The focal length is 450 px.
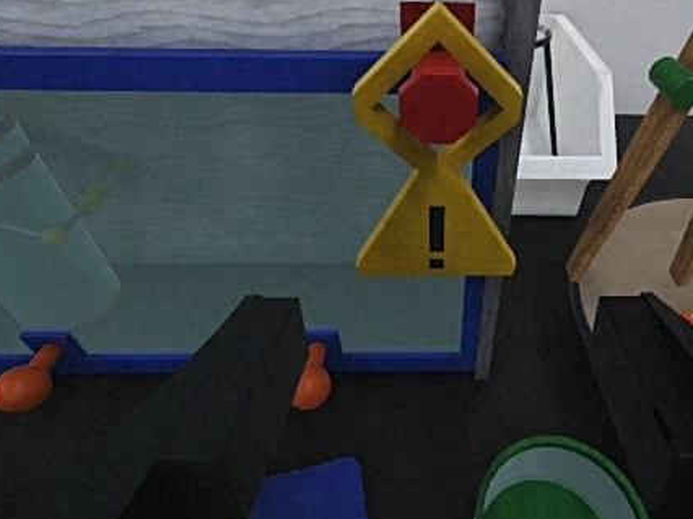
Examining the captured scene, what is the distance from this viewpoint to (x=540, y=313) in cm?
28.3

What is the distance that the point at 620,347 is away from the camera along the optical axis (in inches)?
3.36

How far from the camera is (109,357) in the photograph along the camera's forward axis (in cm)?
28.6

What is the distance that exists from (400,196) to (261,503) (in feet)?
0.542

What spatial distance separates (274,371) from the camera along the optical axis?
10.1cm

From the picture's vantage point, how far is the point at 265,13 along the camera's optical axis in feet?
0.482

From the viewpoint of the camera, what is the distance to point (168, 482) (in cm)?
8.5

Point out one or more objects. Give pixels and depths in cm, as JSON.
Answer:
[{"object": "sign", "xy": [441, 207], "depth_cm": 14.8}, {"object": "peg", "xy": [444, 104], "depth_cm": 10.2}]

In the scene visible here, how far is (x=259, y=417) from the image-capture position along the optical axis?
94 mm

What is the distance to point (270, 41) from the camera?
0.501 feet

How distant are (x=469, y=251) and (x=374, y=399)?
13.2 centimetres

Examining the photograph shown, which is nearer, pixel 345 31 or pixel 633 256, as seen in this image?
pixel 345 31

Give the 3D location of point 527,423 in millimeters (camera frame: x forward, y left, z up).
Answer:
(233, -101, -89)

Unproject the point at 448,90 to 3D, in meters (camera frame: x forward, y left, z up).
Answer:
(0.099, -0.025, 0.040)

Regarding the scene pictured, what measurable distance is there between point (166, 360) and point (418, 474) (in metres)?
0.151

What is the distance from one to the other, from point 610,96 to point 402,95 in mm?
283
